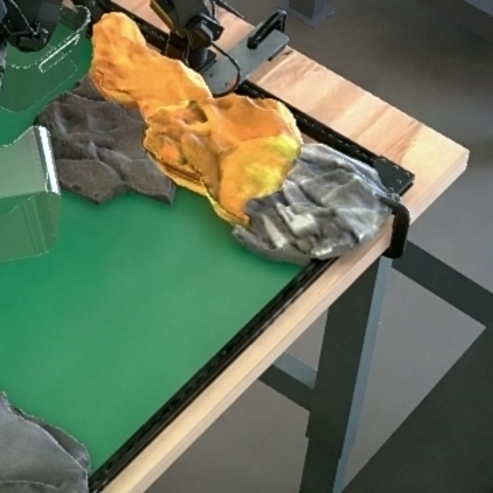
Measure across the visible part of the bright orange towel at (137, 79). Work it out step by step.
Real span ≈ 9.0 cm
Edges: (119, 102), (159, 53)
Apparent span = √((159 - 119)² + (102 - 53)²) = 63 px
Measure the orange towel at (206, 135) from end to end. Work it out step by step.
Real span ≈ 20.7 cm
Edges: (160, 108), (284, 180)
Apparent span = √((284 - 160)² + (180 - 108)²) = 143 px
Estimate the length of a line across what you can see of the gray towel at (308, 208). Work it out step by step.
Real span ≈ 13.4 cm
Edges: (283, 184), (352, 250)
Apparent span = √((352 - 283)² + (250 - 184)²) = 95 px
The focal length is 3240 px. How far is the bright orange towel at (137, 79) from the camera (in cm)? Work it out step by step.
Distance from the camera = focal length · real span / apparent span = 3240 · 9.0 / 63 = 462.9 cm
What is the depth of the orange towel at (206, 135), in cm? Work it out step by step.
Distance from the camera = focal length · real span / apparent span = 3240 · 20.7 / 143 = 469.0 cm
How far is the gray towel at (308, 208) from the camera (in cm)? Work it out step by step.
Distance from the camera = focal length · real span / apparent span = 3240 · 13.4 / 95 = 457.0 cm
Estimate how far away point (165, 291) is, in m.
4.445
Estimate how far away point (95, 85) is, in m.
4.662
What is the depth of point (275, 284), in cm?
446.5
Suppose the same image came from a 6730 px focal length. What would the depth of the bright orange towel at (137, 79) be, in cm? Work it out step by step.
Distance from the camera = focal length · real span / apparent span = 6730 · 9.0 / 63 = 961.4 cm
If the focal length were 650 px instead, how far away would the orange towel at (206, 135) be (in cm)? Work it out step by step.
Distance from the camera = focal length · real span / apparent span = 650 · 20.7 / 143 = 94.1 cm
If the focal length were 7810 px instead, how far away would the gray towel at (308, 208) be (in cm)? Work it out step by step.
Distance from the camera = focal length · real span / apparent span = 7810 · 13.4 / 95 = 1101.6 cm
